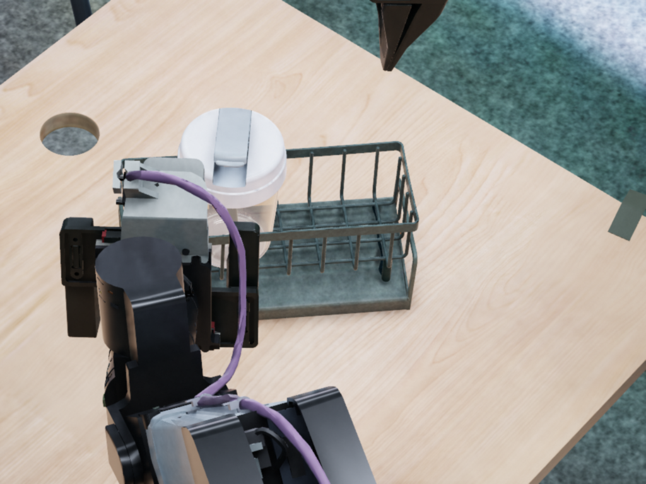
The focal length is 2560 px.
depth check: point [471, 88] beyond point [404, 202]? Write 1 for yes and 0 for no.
1
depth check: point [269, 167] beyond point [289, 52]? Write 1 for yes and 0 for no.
0
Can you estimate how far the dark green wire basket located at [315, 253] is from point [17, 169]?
About 0.9 feet, straight-line.
